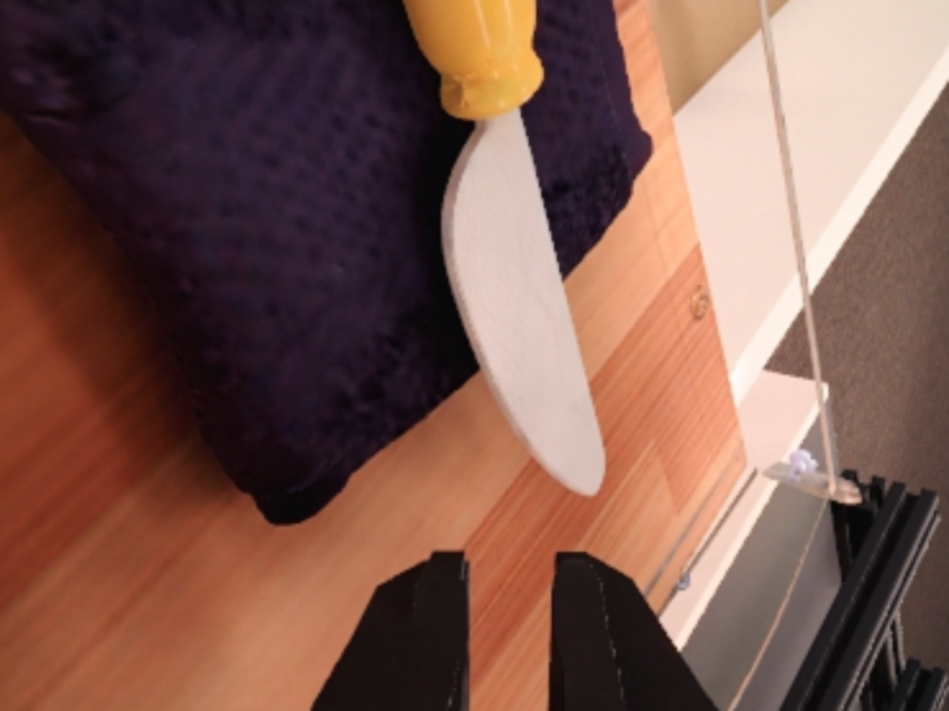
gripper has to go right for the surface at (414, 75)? no
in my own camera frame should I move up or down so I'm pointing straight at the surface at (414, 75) Should be up.
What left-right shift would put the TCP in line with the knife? 0.9 cm to the right to line up with the knife.
